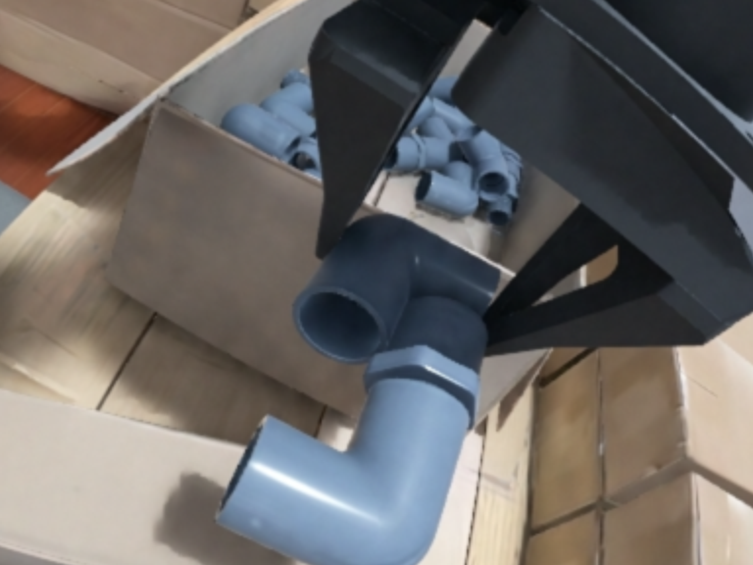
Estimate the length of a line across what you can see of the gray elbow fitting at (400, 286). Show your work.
Real span ≈ 4.3 cm
Opposite edges: (358, 364), (431, 231)
Apparent span = sqrt((431 - 358)^2 + (364 - 231)^2) = 152 px
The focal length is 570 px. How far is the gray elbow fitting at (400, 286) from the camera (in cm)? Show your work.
Distance = focal length * real span / apparent span = 570 * 4.3 / 152 = 16.1 cm
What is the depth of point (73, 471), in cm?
15.1
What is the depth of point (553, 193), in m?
0.375
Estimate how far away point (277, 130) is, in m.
0.298
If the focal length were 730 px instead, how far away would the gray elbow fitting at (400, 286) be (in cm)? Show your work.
Distance = focal length * real span / apparent span = 730 * 4.3 / 152 = 20.7 cm
